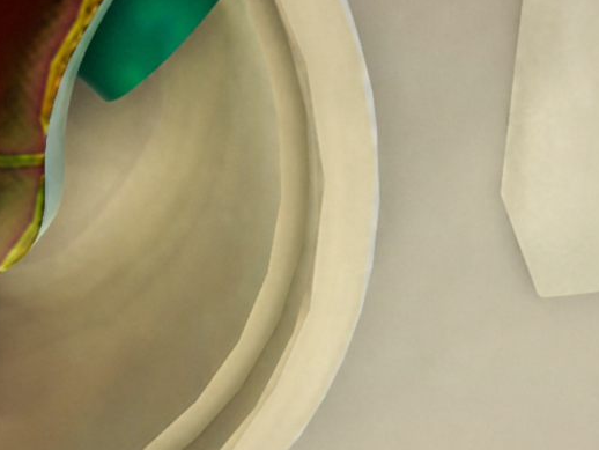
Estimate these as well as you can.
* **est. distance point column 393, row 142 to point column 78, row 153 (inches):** 2.2
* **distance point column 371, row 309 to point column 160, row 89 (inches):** 2.4
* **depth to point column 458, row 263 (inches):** 9.4
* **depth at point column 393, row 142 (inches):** 9.0
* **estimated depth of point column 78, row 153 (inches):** 8.8
